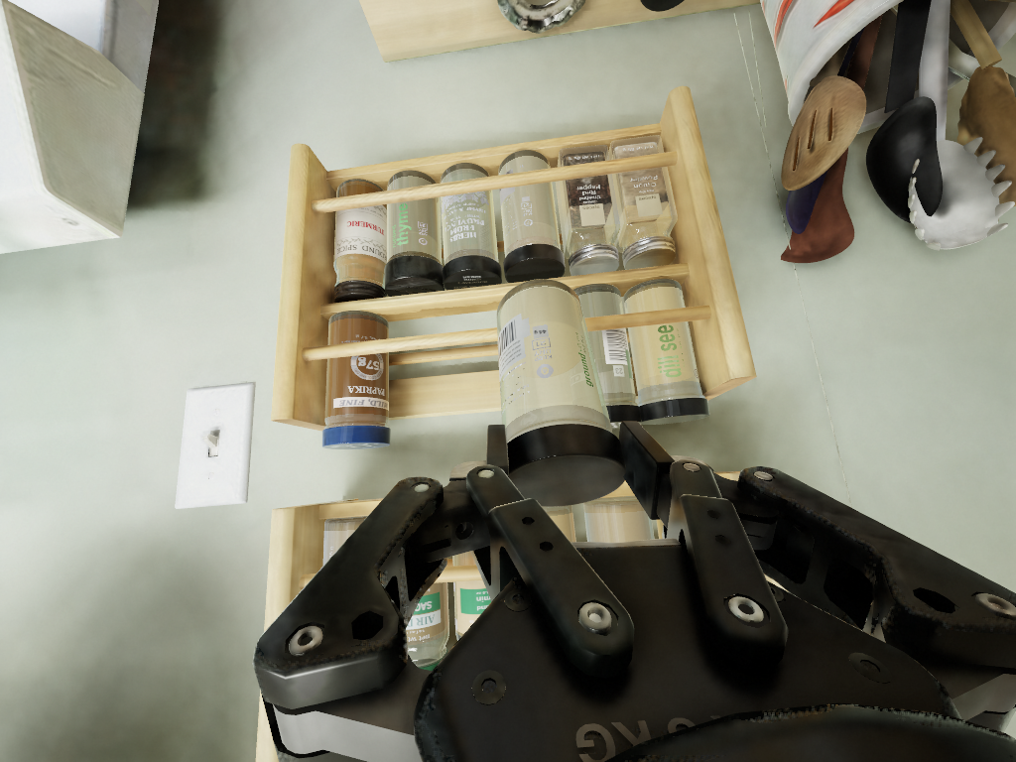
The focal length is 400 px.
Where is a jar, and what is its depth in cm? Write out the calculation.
Location: (666, 358)
Edge pixels: (634, 367), (695, 358)
Size in the image = √((695 − 634)² + (367 − 358)²) = 62 px
Actual size ≈ 4.4 cm
Depth = focal length × actual size / size in the image = 400 × 4.4 / 62 = 28.4 cm
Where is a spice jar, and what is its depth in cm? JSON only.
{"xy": [539, 363], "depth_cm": 17.2}
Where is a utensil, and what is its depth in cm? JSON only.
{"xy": [974, 201], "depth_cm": 32.8}
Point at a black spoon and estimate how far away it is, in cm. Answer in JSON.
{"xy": [920, 127], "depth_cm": 32.7}
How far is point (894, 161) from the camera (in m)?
0.34
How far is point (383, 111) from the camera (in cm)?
45.1
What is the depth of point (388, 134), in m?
0.44
